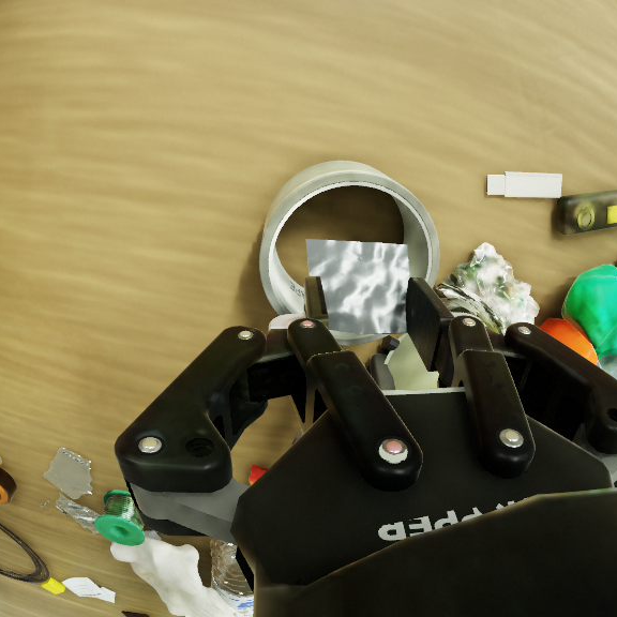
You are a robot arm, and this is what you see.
How far in front of the tool tip does the green toy sit along the tool axis, ignoring sideways offset?
Answer:
3.8 cm
Where does the white cloth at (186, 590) sit laterally compared with the fingertips?
Answer:
left 11.4 cm
right of the claw: the green spool at (119, 507)? Write 1 for yes and 0 for no.
Answer:
0
lateral offset of the grey tape roll at (425, 251) from the gripper fingers?
Answer:
right 3.7 cm
Compute the distance along the gripper's forward axis from the finger tips to the white cloth.
Answer:
0.8 cm
What direction, left or right, puts the gripper in line with the green toy?
Answer:
right
How far must the end effector move forward until its tips are level with the green spool at (119, 507)?
Answer:
5.7 cm
